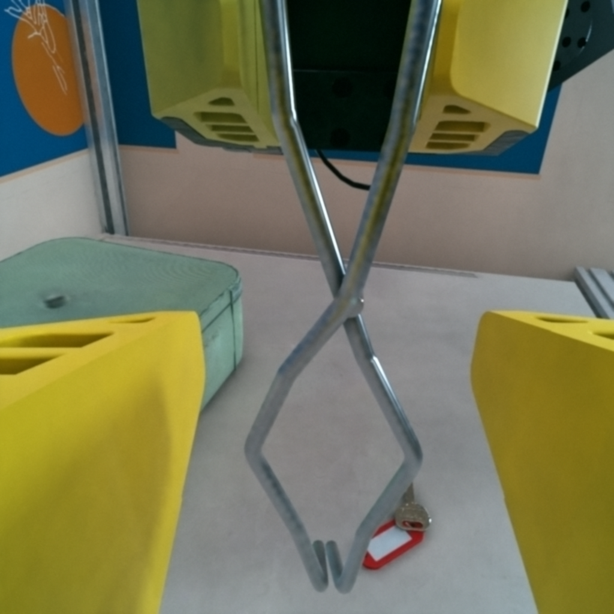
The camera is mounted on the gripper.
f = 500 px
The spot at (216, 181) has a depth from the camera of 77.5 centimeters.
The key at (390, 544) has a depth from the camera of 32.6 centimeters.
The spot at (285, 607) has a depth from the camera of 29.1 centimeters.
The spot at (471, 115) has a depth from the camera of 9.7 centimeters.
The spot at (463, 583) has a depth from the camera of 30.7 centimeters.
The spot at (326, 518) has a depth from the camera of 34.4 centimeters.
